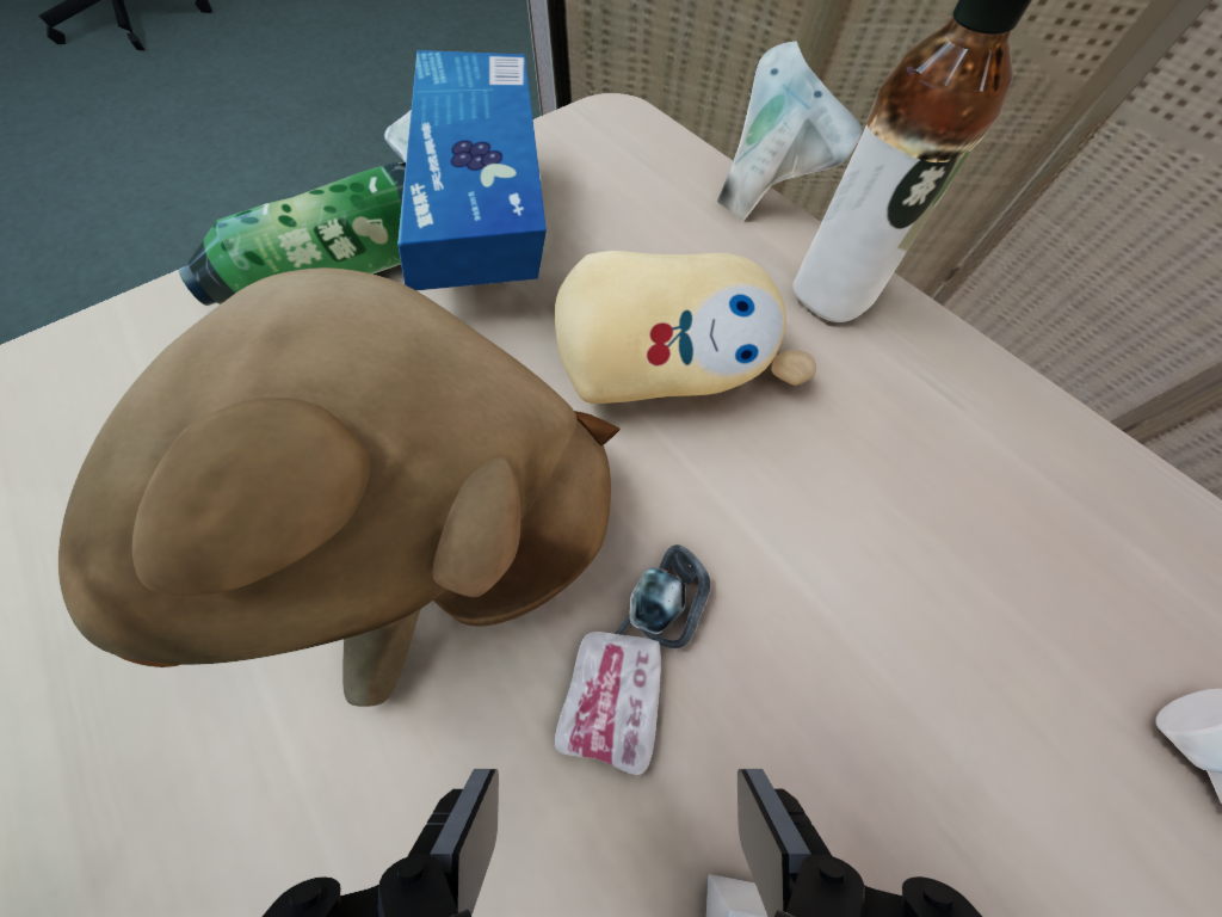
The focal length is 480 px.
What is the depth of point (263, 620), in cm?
14.5
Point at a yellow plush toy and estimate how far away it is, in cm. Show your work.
Location: (678, 315)
Opposite edges: (556, 331), (785, 311)
Apparent size = √((785 − 556)² + (331 − 311)²) = 230 px
Real size ≈ 15.4 cm
Distance from the camera = focal length × real size / apparent size = 480 × 15.4 / 230 = 32.1 cm
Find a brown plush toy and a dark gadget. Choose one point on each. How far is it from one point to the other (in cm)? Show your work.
Brown plush toy: pixel (189, 542), depth ≈ 11.6 cm
Dark gadget: pixel (654, 607), depth ≈ 26.8 cm
Offset in the image plane ≈ 14.1 cm
Depth offset = 26.8 − 11.6 = 15.2 cm
Straight-line distance = √(offset in the image plane² + depth offset²) = √(14.1² + 15.2²) = 20.7 cm
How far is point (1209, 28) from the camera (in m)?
0.677
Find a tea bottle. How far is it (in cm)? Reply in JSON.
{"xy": [952, 99], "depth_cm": 24.6}
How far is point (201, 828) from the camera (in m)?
0.241
